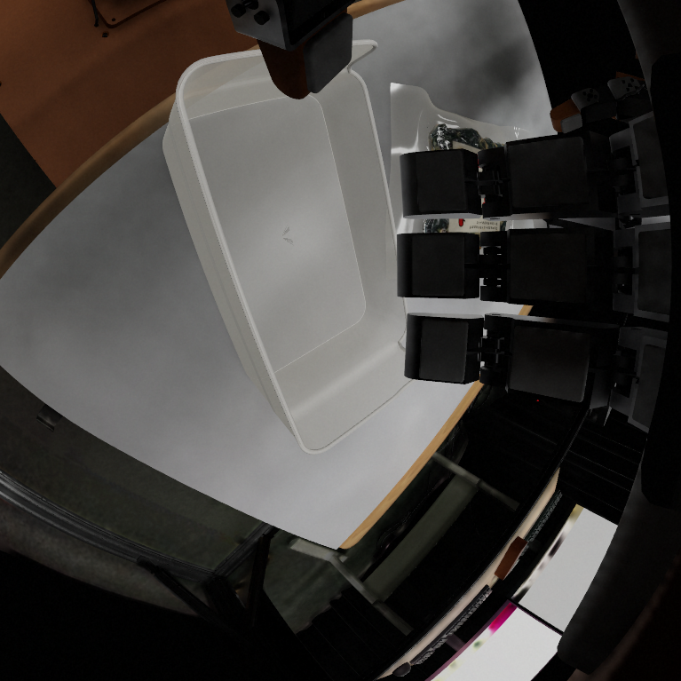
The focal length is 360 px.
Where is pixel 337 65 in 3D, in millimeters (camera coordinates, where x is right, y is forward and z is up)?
(0, 97, 92)

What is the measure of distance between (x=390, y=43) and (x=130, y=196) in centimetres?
26.9

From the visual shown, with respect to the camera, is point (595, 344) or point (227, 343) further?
point (227, 343)

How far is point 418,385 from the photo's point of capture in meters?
0.44

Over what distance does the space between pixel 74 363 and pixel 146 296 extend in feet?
0.23

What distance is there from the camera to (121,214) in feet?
0.62

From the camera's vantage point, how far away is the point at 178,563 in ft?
3.54

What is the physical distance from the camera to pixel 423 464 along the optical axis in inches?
22.52

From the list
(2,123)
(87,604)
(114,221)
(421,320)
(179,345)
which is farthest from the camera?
(87,604)

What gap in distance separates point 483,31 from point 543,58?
1242mm

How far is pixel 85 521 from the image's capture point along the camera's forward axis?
83.1cm

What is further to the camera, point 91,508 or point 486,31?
point 91,508

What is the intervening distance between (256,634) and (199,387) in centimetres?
131.5

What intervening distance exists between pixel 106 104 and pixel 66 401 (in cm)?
44.9

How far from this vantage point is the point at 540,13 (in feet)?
2.87

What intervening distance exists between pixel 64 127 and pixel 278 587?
1.95 m

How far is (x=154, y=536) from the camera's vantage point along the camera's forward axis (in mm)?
1011

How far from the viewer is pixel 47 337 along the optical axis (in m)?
0.18

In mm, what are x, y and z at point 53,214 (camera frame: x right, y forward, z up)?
(-189, 175, 79)

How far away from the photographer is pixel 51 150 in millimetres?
348

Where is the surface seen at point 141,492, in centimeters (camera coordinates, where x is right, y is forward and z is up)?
(-60.5, 93.7, -47.8)

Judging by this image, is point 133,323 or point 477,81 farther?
point 477,81

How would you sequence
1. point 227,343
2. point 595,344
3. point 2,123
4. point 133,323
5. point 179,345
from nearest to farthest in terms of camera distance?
point 595,344 < point 133,323 < point 179,345 < point 227,343 < point 2,123
